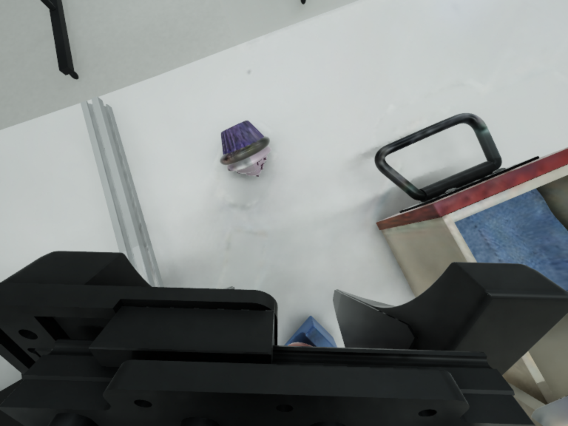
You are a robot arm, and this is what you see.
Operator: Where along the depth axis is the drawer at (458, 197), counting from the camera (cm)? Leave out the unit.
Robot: 12.8
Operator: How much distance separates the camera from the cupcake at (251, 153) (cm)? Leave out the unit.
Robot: 18.7
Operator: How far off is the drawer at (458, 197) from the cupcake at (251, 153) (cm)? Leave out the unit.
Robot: 15.6
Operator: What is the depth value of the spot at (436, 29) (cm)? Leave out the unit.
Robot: 25.0
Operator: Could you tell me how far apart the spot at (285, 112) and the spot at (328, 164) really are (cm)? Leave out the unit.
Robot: 8.0
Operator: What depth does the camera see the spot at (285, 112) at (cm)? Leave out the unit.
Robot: 24.1
